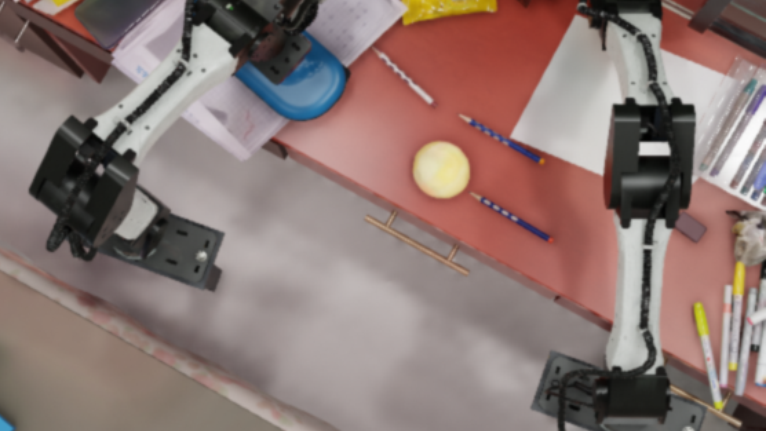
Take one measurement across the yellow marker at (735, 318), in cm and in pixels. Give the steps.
True size: about 13.9 cm
Endpoints: (732, 370), (740, 261)
Apparent size = sqrt((740 - 732)^2 + (370 - 261)^2) = 109 px
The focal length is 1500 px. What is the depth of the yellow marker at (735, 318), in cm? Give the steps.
Distance from the camera = focal length * true size / apparent size = 1500 * 13.9 / 109 = 191.3 cm
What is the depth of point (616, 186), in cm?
169.1
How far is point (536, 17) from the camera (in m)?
1.98
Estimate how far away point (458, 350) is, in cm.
269.2
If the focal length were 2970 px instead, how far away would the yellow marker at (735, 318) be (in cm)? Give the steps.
Distance from the camera = focal length * true size / apparent size = 2970 * 13.9 / 109 = 378.7 cm
